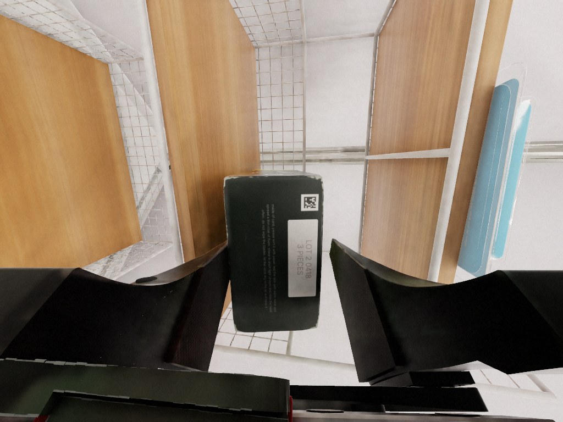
farther from camera: the surface at (239, 256) or the surface at (306, 382)? Use a full sentence. -> As for the surface at (239, 256) and the surface at (306, 382), the farther away is the surface at (306, 382).
camera distance: the white wire shelf at (480, 12) less than the surface at (154, 365)? -> no
Find the distance between the surface at (274, 204) and the white wire shelf at (480, 12). Use a full sentence. -> Between the surface at (274, 204) and the white wire shelf at (480, 12), the distance is 0.124 meters.
How far away does the surface at (552, 175) sit from the point where this was shot? Use a full sentence. -> In camera coordinates, the surface at (552, 175) has a depth of 0.386 meters.
Quick one: depth of the surface at (274, 204)? Use a full sentence. -> The range from the camera to the surface at (274, 204) is 0.110 meters.
How far is the surface at (552, 175) to the surface at (306, 382)? Use a full sentence. -> A straight line from the surface at (552, 175) to the surface at (306, 382) would be 0.583 meters long.
Identify whichever of the surface at (10, 89) and the surface at (408, 233) lies farther from the camera. Use a full sentence. -> Of the two, the surface at (10, 89) and the surface at (408, 233), the farther is the surface at (10, 89).
